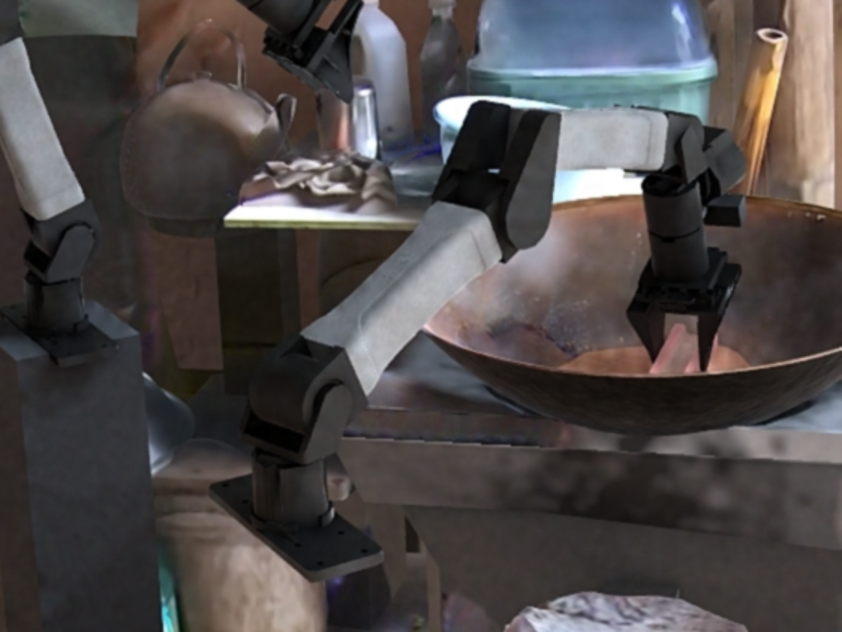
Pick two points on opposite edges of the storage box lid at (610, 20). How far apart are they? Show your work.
Physical size ≈ 30.5 cm
Opposite edges: (476, 26), (705, 17)
Apparent size = √((705 - 476)² + (26 - 17)²) = 229 px
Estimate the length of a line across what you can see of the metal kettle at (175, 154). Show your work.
Physical size ≈ 23.9 cm
Opposite edges: (128, 202), (245, 85)
Apparent size = √((245 - 128)² + (202 - 85)²) = 165 px
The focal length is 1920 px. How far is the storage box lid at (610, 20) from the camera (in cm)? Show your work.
Depth = focal length · physical size / apparent size = 1920 · 30.5 / 229 = 255.7 cm
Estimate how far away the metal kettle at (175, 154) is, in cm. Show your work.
Depth = focal length · physical size / apparent size = 1920 · 23.9 / 165 = 278.1 cm
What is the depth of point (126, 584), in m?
2.133
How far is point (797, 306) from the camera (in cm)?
201.3
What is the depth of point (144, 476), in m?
2.115
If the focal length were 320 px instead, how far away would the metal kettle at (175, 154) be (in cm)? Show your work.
Depth = focal length · physical size / apparent size = 320 · 23.9 / 165 = 46.4 cm
